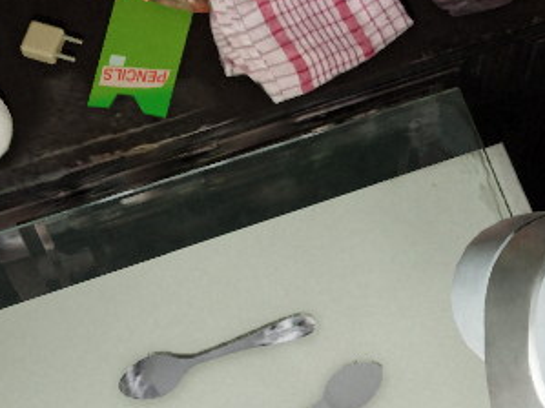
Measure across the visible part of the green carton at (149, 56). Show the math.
True size ≈ 7.4 cm
Edge pixels: (103, 44), (180, 64)
Apparent size = √((180 - 103)² + (64 - 44)²) = 80 px
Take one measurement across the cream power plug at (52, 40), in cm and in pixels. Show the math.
True size ≈ 3.4 cm
Edge pixels: (46, 61), (56, 27)
Apparent size = √((56 - 46)² + (61 - 27)²) = 35 px
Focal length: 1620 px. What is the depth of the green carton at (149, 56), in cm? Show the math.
Depth = focal length · true size / apparent size = 1620 · 7.4 / 80 = 149.8 cm
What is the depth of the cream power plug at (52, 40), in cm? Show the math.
Depth = focal length · true size / apparent size = 1620 · 3.4 / 35 = 157.4 cm
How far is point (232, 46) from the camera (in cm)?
147.8
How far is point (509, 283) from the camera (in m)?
0.805
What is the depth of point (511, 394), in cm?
80.5
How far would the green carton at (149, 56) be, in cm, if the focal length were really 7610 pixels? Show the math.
Depth = focal length · true size / apparent size = 7610 · 7.4 / 80 = 703.9 cm
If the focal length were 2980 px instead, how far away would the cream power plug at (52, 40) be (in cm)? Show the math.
Depth = focal length · true size / apparent size = 2980 · 3.4 / 35 = 289.5 cm
